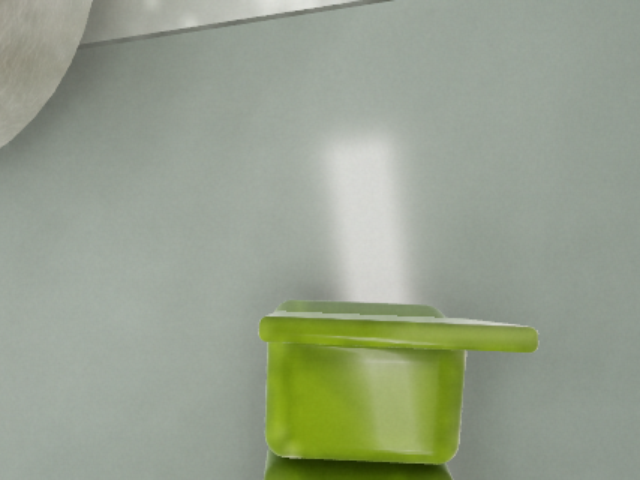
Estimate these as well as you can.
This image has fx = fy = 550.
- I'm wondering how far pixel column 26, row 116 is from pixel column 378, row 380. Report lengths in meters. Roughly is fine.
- 0.07 meters
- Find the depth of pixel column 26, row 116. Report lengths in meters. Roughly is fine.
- 0.09 meters
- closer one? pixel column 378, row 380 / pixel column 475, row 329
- pixel column 475, row 329
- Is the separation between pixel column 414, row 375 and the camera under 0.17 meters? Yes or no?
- yes
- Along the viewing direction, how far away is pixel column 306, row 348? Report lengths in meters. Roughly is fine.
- 0.09 meters
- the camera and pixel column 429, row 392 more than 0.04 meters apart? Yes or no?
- yes
